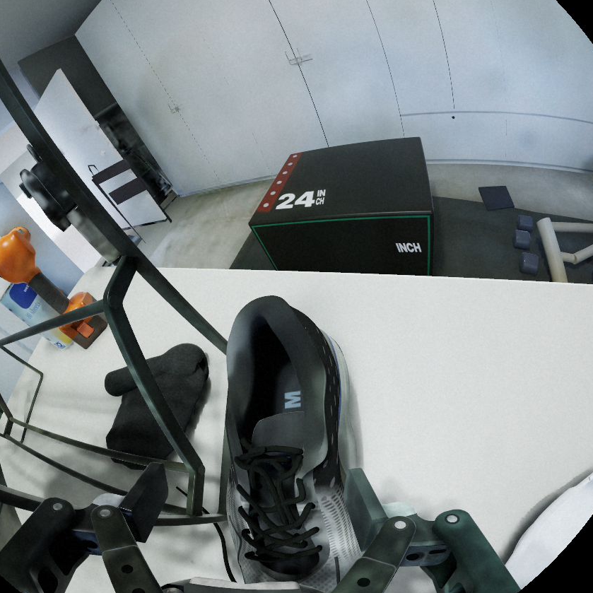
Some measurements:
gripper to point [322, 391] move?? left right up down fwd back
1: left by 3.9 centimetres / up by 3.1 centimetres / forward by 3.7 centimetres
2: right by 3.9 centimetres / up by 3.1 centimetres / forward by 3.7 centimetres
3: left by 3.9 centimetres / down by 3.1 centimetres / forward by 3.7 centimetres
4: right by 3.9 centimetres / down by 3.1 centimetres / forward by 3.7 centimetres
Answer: 2
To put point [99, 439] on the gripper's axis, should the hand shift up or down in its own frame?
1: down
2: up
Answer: 1
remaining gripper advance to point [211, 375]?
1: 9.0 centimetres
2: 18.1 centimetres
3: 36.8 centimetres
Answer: 2
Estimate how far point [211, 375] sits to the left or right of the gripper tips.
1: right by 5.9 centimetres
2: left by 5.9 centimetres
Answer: 2
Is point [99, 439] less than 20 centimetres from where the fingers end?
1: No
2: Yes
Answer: 1
